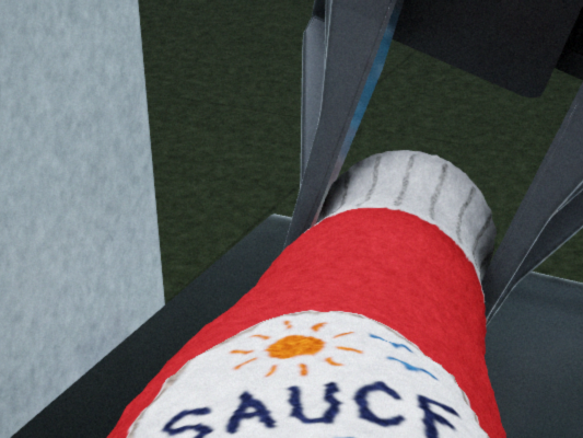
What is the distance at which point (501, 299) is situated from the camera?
1.454 feet

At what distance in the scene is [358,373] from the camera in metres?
0.307

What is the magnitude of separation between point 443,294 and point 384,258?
1.4cm

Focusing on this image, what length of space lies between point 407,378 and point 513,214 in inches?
83.11

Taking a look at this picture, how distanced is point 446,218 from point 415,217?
18 mm

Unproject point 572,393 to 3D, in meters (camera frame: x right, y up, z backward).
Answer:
(0.076, -0.047, -0.511)

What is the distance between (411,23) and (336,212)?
82mm

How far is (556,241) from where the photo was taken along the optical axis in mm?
453

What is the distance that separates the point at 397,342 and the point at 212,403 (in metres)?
0.039

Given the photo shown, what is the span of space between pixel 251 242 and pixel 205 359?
27.3cm

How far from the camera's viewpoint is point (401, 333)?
33.1 centimetres

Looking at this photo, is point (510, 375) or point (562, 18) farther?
point (510, 375)

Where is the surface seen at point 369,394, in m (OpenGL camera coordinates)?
(0.012, -0.028, -0.301)

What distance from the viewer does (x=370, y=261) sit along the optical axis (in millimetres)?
369

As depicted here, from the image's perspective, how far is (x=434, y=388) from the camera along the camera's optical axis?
31.1 cm

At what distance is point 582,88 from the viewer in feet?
1.354

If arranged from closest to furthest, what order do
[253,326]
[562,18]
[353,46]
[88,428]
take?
1. [253,326]
2. [353,46]
3. [562,18]
4. [88,428]

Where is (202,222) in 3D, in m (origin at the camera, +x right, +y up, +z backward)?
(-0.112, -0.005, -2.408)

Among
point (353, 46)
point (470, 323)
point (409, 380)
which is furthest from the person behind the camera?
point (353, 46)

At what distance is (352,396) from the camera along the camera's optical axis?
0.300 meters

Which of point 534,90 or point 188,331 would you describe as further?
point 188,331

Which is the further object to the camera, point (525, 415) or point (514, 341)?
point (514, 341)

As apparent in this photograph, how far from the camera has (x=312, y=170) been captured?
42.5cm
